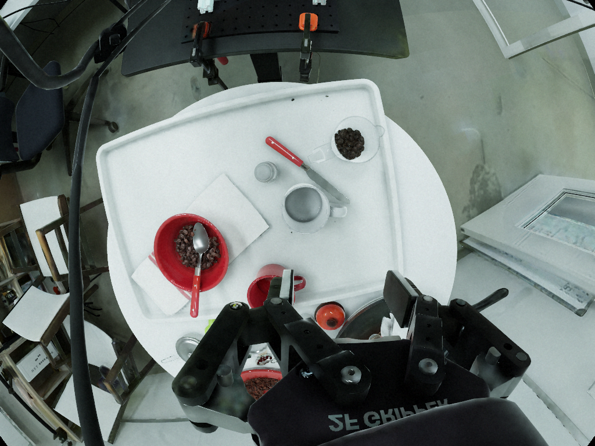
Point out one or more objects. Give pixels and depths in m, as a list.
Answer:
- red handled spoon (203, 240): 0.498 m
- red bowl (164, 254): 0.475 m
- red handled knife (314, 173): 0.488 m
- chair (37, 305): 0.730 m

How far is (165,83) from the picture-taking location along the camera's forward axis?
1.087 meters

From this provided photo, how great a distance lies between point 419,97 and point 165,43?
4.068 feet

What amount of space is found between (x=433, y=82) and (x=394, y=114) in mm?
344

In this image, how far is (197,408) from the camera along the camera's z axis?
6.1 centimetres

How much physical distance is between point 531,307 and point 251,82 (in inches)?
63.46

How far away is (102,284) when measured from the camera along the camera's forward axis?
131.3cm

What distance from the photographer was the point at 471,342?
90 millimetres

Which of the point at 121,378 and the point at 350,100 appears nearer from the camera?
the point at 350,100

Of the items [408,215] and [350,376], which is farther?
[408,215]

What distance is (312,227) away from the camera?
44.6 cm

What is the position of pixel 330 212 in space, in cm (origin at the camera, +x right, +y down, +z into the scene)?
(5.5, -1.8, 42.2)

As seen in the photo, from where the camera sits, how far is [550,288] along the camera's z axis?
629mm

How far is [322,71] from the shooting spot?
3.625ft

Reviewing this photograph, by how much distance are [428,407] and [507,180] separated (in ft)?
5.935

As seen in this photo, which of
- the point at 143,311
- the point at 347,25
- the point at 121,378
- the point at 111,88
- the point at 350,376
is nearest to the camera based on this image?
the point at 350,376

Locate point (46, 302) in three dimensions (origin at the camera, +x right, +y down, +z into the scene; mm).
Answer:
(-1251, 396, 766)

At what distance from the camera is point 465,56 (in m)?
1.069
